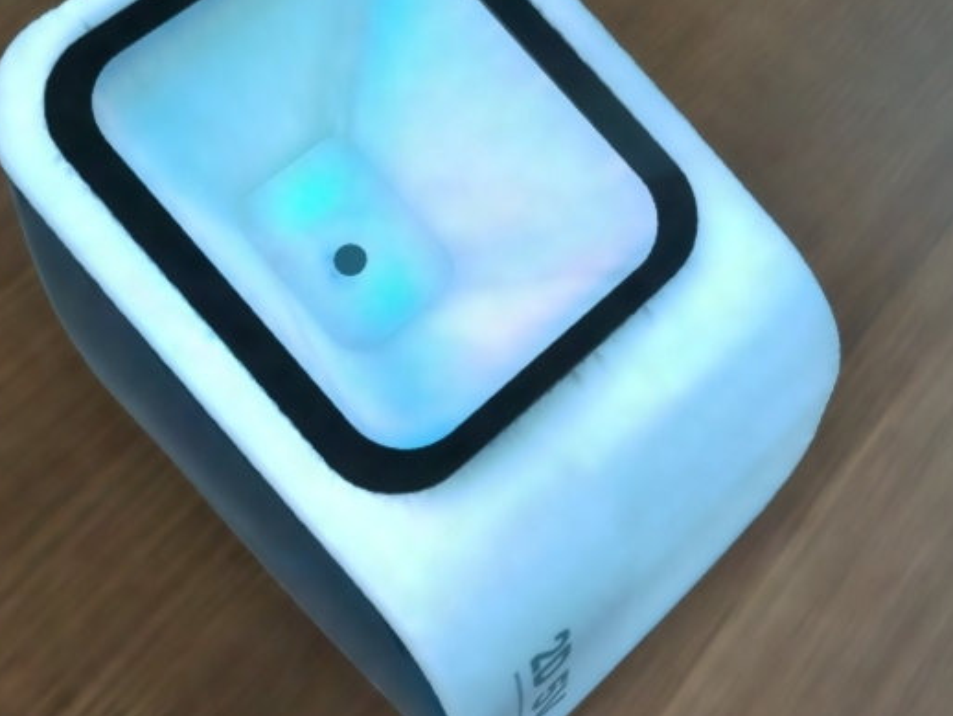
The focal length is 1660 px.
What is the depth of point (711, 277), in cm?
25.7
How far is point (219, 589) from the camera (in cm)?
28.7
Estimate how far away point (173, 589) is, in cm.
28.6
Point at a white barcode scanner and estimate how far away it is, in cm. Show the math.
Position in the image: (273, 166)
Opposite edges: (184, 473), (639, 68)
Apparent span = √((639 − 184)² + (473 − 68)²) = 609 px
True span ≈ 9.5 cm
Distance = focal length × true span ÷ apparent span = 1660 × 9.5 ÷ 609 = 25.9 cm
